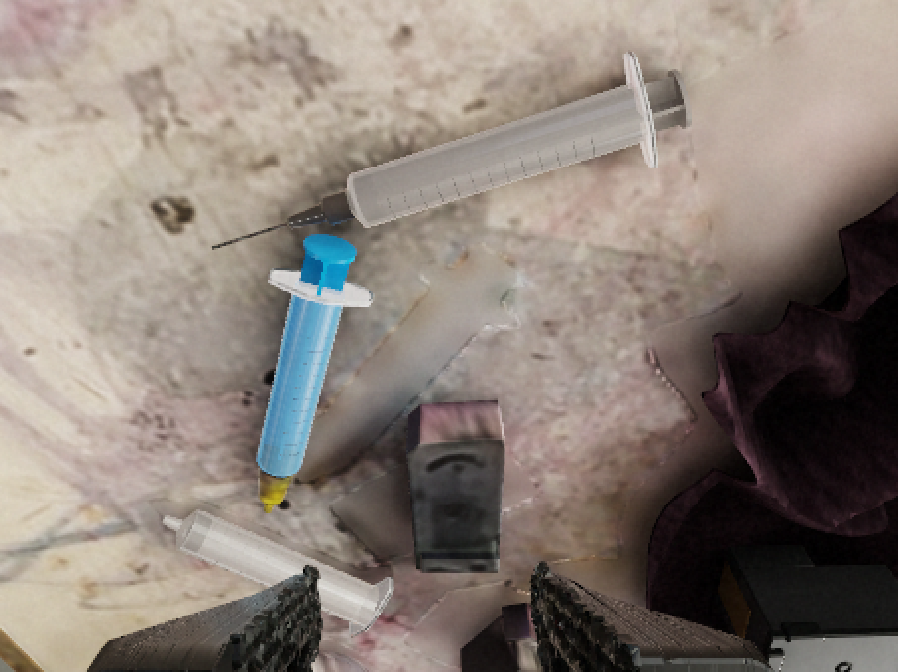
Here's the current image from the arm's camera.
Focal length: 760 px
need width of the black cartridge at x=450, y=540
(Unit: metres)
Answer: 0.030 metres
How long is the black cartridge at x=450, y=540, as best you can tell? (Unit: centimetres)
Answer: 5.8 centimetres
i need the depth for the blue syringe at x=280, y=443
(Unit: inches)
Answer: 9.4 inches
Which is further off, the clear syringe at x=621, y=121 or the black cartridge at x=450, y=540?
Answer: The black cartridge
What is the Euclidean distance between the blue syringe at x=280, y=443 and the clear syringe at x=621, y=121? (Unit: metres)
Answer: 0.138 metres
